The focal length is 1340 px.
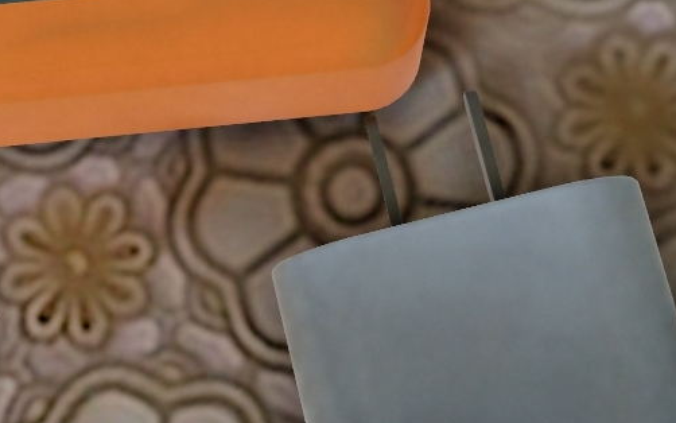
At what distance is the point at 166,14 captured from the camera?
15.7 cm

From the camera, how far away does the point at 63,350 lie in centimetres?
17.9

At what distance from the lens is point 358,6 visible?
15.7cm

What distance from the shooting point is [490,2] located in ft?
0.603

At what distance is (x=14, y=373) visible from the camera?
7.01 inches

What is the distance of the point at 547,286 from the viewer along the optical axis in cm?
14.7

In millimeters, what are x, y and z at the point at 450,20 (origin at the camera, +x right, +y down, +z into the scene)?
(15, -26, 184)

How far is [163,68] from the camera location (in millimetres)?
156

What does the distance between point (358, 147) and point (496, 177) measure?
0.027m

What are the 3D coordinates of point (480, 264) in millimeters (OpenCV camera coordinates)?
(16, 6, 148)

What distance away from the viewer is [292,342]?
0.509ft

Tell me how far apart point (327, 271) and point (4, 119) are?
0.152 feet

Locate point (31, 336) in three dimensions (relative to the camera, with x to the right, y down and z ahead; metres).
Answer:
(-0.041, 0.017, 0.179)

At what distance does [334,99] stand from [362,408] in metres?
0.043

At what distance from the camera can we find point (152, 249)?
181 millimetres
